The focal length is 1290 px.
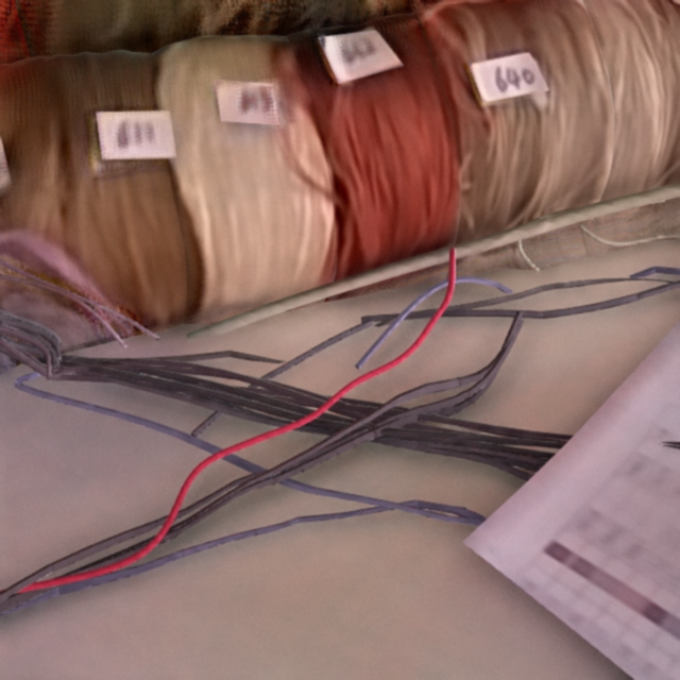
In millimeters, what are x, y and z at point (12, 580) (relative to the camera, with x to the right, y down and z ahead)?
(-99, 73, 392)

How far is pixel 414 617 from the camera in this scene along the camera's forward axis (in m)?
0.380

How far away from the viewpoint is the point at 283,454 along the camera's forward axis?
0.428m

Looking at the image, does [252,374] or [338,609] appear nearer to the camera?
[338,609]

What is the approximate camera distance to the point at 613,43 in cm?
46.2

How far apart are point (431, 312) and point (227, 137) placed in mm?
98

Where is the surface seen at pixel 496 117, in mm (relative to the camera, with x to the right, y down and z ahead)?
(55, -79, 457)

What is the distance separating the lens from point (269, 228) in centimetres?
44.6

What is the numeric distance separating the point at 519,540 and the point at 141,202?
0.565 ft

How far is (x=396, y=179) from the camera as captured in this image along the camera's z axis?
0.449 m

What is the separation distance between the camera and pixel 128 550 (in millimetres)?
394

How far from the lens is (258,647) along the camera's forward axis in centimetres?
37.4

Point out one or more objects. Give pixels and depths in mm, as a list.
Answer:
- thread rack [530, 230]: 471 mm
- red thread [197, 472]: 406 mm

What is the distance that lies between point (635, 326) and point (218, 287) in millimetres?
152

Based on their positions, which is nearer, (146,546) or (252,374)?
(146,546)

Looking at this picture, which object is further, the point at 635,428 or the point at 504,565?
the point at 635,428

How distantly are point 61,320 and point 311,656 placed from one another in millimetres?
163

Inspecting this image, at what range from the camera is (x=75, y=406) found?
438 millimetres
